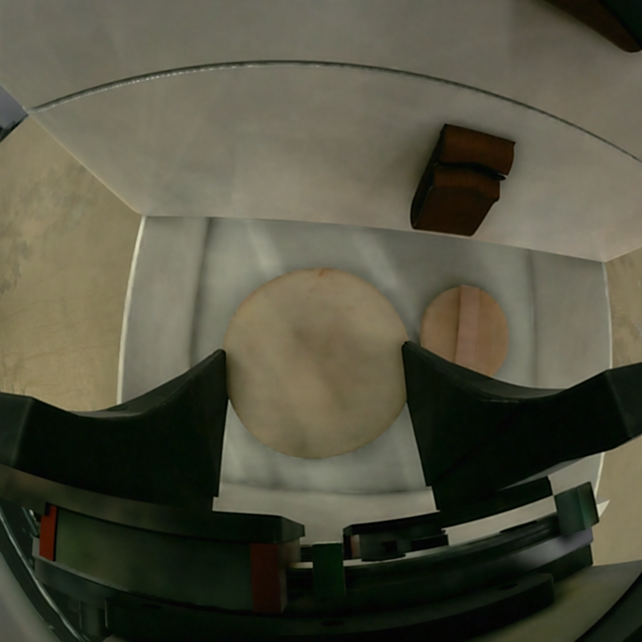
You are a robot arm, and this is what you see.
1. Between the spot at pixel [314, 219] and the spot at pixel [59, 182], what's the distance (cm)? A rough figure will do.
Approximately 27 centimeters.
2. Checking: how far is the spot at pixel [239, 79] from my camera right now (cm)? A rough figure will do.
Maybe 5 centimeters.
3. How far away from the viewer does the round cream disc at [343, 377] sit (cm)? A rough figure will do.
Estimated at 14 centimeters.
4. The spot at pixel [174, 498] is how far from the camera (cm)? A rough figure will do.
The depth is 8 centimeters.
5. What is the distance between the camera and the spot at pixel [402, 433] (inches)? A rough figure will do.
Estimated at 7 inches.
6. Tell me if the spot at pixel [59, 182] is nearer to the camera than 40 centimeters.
yep
